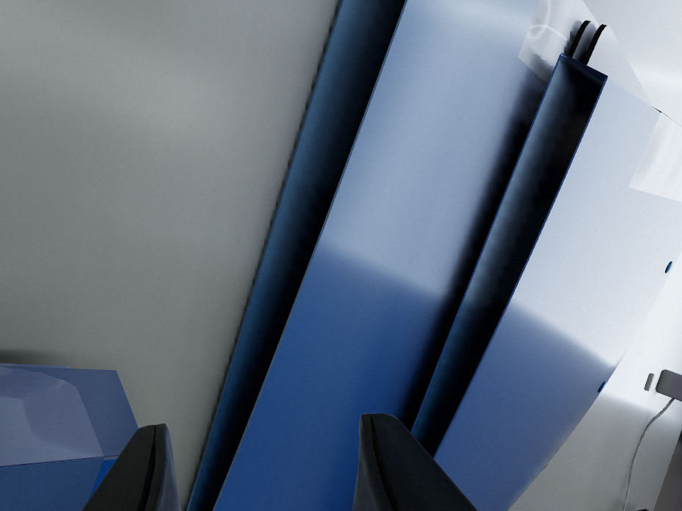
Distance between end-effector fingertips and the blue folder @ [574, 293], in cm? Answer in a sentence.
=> The Euclidean distance from the gripper fingertips to the blue folder @ [574, 293] is 29.9 cm.
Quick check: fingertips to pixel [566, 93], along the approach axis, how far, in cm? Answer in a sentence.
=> The approach-axis offset between the TCP and pixel [566, 93] is 21.4 cm.
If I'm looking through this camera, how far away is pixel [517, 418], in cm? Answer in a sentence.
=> Pixel [517, 418] sits 38.0 cm from the camera.
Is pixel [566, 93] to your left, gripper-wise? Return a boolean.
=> false
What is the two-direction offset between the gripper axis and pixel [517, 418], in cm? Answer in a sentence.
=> The alignment correction needed for pixel [517, 418] in the gripper's frame is 12.5 cm right and 19.4 cm down.
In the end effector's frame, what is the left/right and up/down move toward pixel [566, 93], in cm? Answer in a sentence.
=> To line the gripper up with pixel [566, 93] in its own frame, it should move 11.8 cm right and 4.1 cm down.
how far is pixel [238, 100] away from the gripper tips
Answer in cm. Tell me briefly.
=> Straight-line range from the fingertips to pixel [238, 100]: 11.6 cm.
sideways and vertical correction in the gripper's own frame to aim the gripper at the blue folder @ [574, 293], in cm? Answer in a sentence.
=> To center the blue folder @ [574, 293] on the tool axis, the gripper moves 14.3 cm right and 13.5 cm down.
